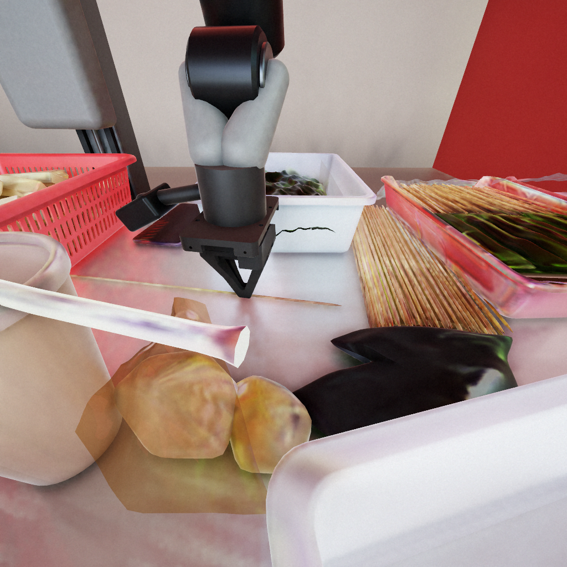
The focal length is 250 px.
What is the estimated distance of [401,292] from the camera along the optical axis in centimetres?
29.3

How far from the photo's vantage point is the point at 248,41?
16.6 cm

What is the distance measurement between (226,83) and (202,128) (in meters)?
0.034

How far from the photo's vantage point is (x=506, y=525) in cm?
13.8

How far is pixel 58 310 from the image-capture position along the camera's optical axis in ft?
0.260

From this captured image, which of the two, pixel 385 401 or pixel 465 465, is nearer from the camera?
pixel 465 465

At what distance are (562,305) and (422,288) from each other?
0.120 m

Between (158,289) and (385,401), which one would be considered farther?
(158,289)

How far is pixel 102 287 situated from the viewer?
0.308 m

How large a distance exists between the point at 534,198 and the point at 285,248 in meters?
0.455

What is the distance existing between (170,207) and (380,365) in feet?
0.767

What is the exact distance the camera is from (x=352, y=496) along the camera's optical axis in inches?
3.41

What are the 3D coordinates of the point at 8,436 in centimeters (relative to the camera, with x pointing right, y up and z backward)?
(-12.0, -6.7, -11.0)

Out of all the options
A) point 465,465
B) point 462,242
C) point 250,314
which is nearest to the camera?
point 465,465

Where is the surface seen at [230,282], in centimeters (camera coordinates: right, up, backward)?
(-5.8, 0.2, -27.6)

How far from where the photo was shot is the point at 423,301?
10.97 inches

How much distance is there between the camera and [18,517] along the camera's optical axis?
0.459 ft
